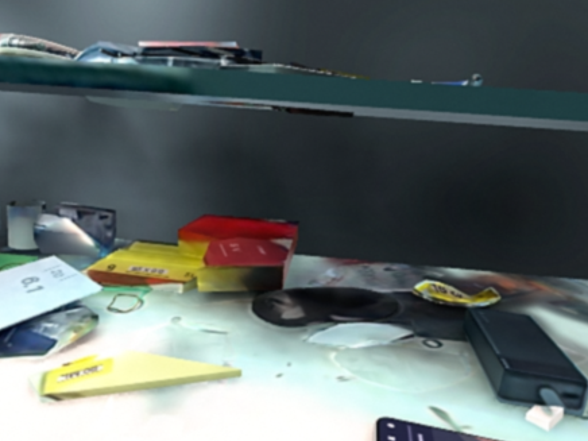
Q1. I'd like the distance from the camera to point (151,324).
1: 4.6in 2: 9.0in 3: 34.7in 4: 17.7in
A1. 4

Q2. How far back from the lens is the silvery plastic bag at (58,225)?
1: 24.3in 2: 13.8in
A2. 1

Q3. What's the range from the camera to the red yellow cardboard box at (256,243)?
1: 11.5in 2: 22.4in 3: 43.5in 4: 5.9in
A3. 2

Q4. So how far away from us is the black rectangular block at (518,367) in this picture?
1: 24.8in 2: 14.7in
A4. 2

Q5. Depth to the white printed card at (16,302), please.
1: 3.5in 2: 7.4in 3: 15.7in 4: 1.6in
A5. 3

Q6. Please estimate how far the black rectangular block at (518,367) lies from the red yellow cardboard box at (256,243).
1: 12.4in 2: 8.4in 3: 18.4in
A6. 1

